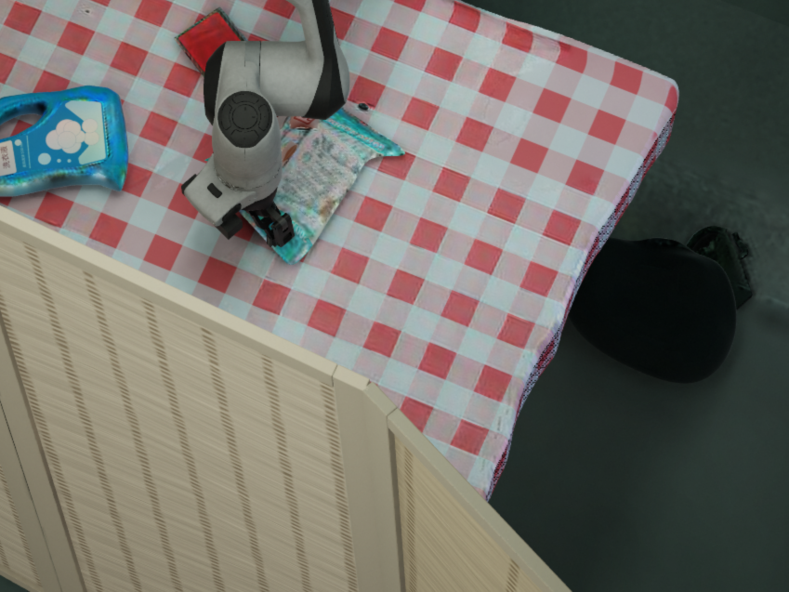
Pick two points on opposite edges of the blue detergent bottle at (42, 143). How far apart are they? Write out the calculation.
Actual span ≈ 13.7 cm
Edge pixels: (40, 92), (45, 190)
Span in the image = √((45 − 40)² + (190 − 92)²) = 98 px
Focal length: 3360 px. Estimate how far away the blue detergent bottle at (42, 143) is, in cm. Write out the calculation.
Depth = focal length × actual span / span in the image = 3360 × 13.7 / 98 = 469.7 cm
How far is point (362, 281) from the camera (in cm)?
448.4
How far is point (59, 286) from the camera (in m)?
3.61
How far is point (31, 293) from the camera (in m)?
3.69
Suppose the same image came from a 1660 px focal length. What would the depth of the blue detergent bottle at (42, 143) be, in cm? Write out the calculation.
Depth = focal length × actual span / span in the image = 1660 × 13.7 / 98 = 232.1 cm
